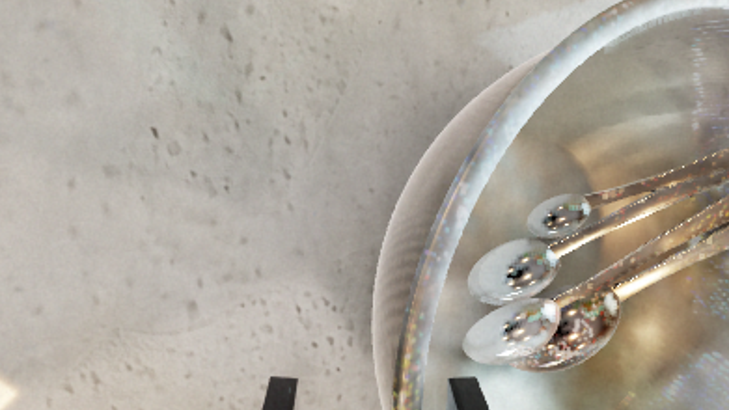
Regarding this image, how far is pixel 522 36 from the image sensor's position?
0.22 meters

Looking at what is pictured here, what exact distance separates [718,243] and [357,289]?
12.6cm

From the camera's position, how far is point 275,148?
18.6 cm

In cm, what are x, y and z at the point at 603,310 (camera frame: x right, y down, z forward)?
(8.3, 3.6, 21.7)

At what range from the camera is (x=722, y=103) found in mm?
217

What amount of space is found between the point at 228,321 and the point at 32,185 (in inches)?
2.73

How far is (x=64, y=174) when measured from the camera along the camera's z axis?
15.9 centimetres

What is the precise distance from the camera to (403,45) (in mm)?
200

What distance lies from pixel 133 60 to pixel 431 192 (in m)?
0.09

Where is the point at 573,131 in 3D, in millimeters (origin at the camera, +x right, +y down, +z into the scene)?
(82, -30, 237)

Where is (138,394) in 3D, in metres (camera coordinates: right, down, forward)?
(-0.066, 0.055, 0.181)

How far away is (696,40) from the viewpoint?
0.619ft

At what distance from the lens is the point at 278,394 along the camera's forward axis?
13.5cm

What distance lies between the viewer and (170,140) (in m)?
0.17

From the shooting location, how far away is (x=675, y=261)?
0.710 feet
